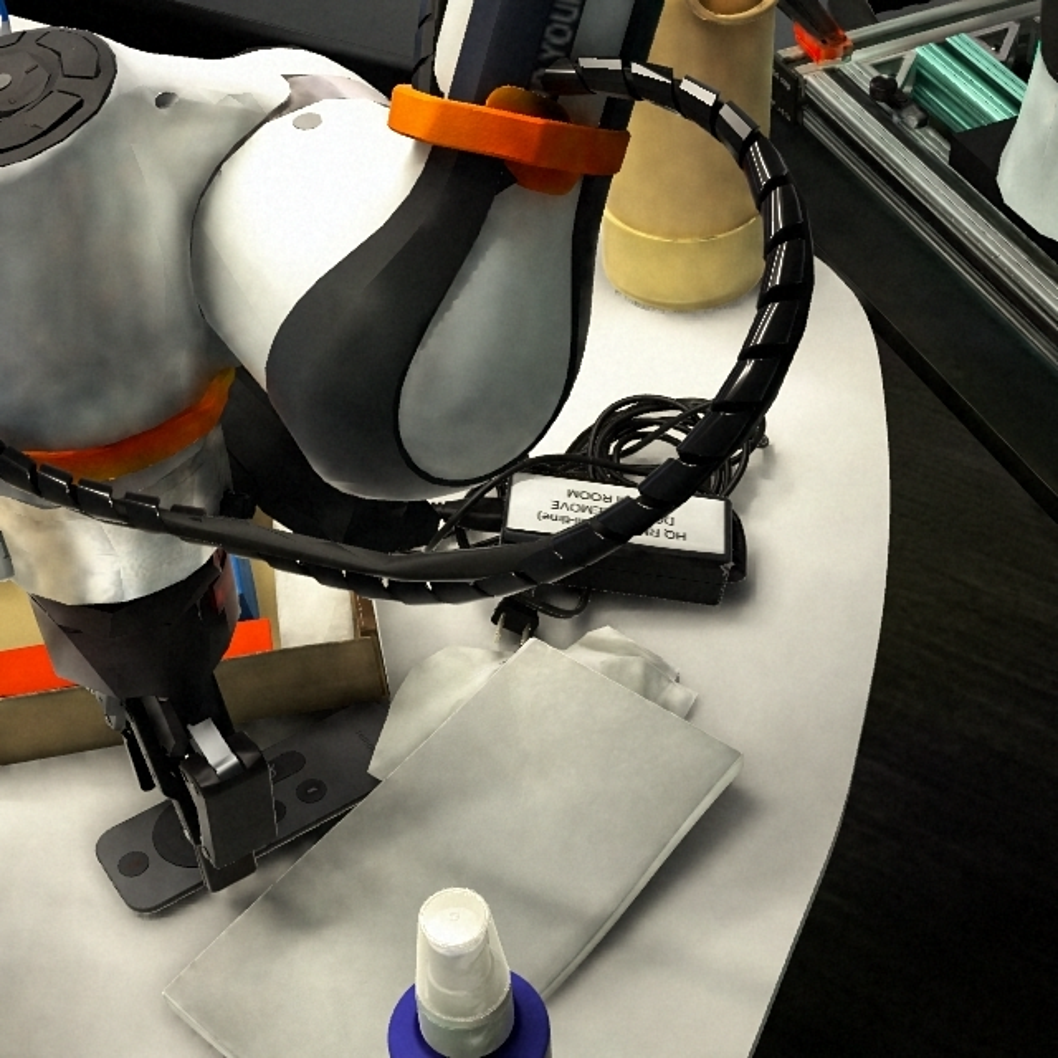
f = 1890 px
What is the depth value of the white bottle cap at pixel 450,944? Report lengths in millimetres. Answer in JSON. -> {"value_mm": 536}
Edge to edge, how wide is the white bottle cap at pixel 450,944? Report lengths in millimetres. Answer in JSON. -> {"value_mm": 26}
length the white bottle cap at pixel 450,944 please
Report lengths in millimetres. Answer in JSON. -> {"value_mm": 40}
